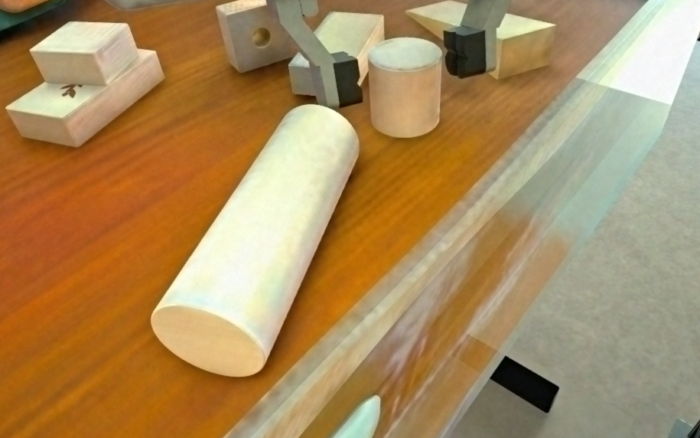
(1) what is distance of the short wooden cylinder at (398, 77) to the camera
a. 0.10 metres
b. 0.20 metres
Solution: b.
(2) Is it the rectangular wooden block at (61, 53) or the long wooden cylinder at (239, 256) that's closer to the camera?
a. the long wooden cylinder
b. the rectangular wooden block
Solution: a.
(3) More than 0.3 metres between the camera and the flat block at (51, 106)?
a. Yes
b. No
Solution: b.
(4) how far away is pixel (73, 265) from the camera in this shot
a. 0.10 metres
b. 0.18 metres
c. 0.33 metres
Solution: b.
